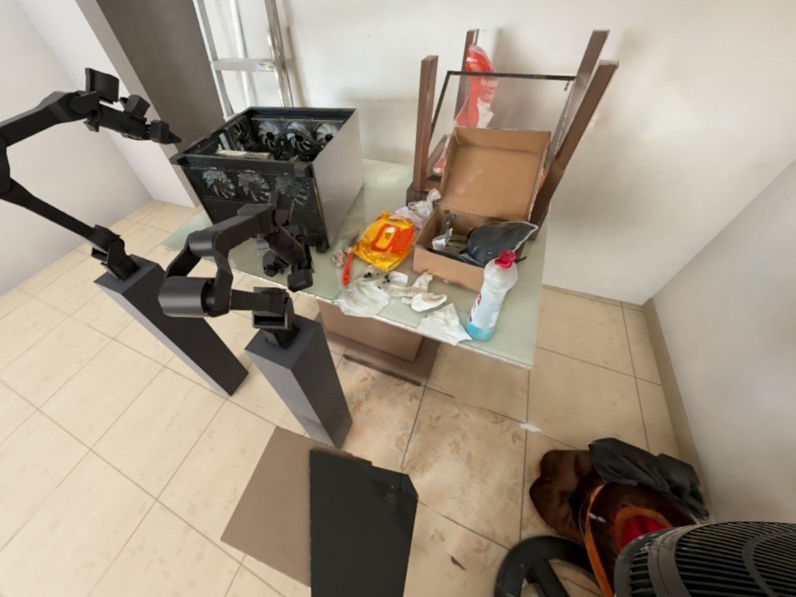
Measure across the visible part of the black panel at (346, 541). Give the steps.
True span ≈ 25.5 cm
Opposite edges: (310, 536), (410, 551)
Span in pixels = √((410 − 310)² + (551 − 536)²) = 101 px
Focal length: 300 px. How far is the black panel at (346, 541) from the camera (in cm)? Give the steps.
Depth = focal length × true span / span in pixels = 300 × 25.5 / 101 = 75.7 cm
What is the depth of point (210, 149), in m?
0.965
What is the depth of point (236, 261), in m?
0.945
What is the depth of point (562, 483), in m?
1.101
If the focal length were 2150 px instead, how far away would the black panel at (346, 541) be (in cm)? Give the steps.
Depth = focal length × true span / span in pixels = 2150 × 25.5 / 101 = 542.8 cm
